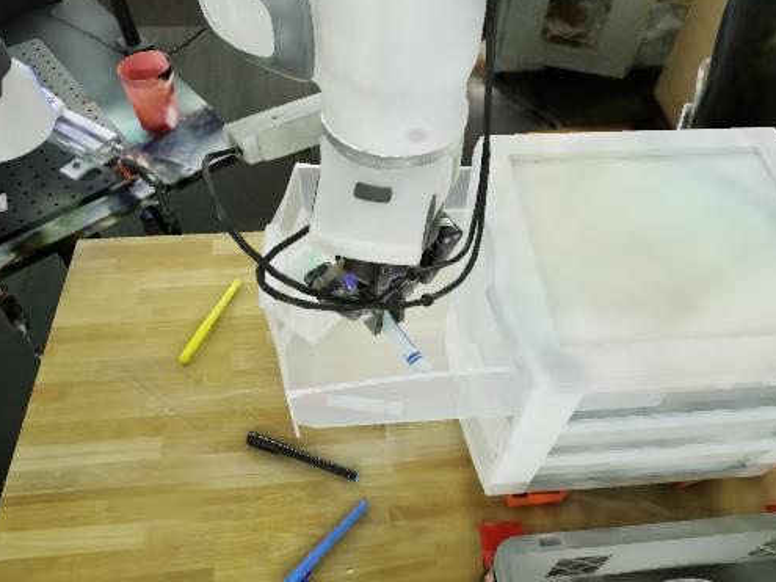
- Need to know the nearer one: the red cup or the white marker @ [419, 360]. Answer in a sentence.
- The nearer one is the white marker.
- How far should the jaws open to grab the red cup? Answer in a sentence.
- It measures about 2.8 inches.
